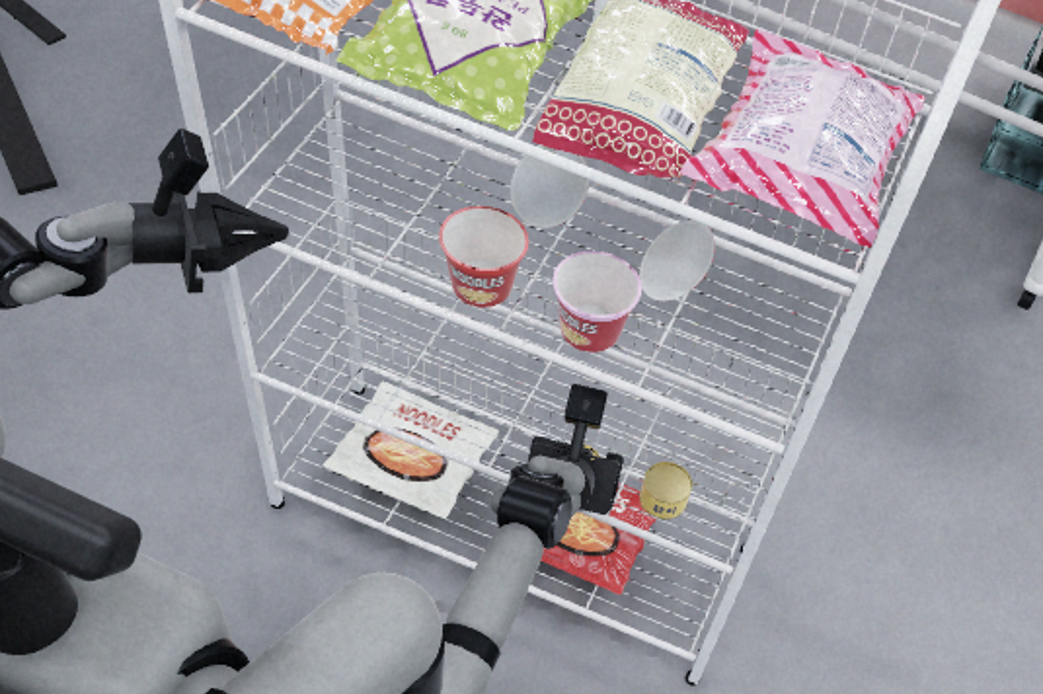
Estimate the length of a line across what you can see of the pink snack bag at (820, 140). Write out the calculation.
Physical span ≈ 15.3 cm
Endpoints: (731, 105), (886, 166)
Span in the image = √((886 - 731)² + (166 - 105)²) = 167 px
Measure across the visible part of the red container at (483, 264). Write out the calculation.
Physical span ≈ 10.7 cm
Endpoints: (483, 206), (483, 307)
Span in the image = 307 - 206 = 101 px
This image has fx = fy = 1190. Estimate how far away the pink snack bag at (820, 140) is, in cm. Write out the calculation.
Depth = focal length × physical span / span in the image = 1190 × 15.3 / 167 = 109.0 cm
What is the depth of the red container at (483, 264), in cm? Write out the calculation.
Depth = focal length × physical span / span in the image = 1190 × 10.7 / 101 = 126.1 cm
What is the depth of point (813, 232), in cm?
229.3
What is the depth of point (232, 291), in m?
1.397
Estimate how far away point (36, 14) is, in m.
2.257
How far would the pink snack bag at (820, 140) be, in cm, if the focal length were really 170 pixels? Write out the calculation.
Depth = focal length × physical span / span in the image = 170 × 15.3 / 167 = 15.6 cm
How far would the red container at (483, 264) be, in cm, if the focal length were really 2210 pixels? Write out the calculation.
Depth = focal length × physical span / span in the image = 2210 × 10.7 / 101 = 234.1 cm
